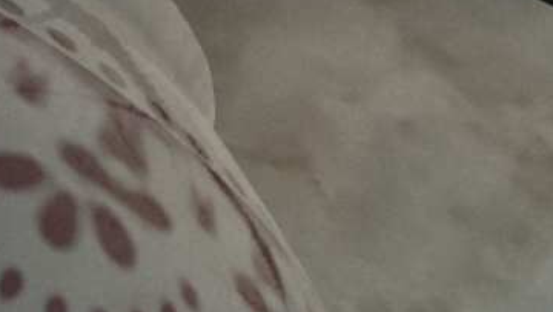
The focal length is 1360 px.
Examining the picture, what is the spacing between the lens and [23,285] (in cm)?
6.6

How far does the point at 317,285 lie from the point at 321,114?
0.033 meters

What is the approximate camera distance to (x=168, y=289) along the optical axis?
7.3 cm

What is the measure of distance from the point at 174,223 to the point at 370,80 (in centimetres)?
17.8

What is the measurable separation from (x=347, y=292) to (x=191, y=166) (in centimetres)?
17.9

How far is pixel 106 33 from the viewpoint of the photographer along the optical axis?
9.4cm

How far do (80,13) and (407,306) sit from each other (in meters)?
0.175

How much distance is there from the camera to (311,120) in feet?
0.835

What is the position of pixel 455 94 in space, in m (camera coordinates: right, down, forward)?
(0.033, -0.011, 0.252)

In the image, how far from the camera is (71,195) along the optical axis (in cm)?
7.1

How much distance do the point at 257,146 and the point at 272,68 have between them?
0.015 metres

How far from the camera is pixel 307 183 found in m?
0.257

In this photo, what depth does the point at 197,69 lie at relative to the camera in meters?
0.119

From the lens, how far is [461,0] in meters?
0.248

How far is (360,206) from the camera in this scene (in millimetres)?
257

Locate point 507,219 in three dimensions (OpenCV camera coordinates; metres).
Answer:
(0.043, 0.012, 0.255)

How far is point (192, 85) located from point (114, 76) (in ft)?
0.110

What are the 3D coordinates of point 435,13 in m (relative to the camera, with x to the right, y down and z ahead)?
(0.029, -0.026, 0.249)
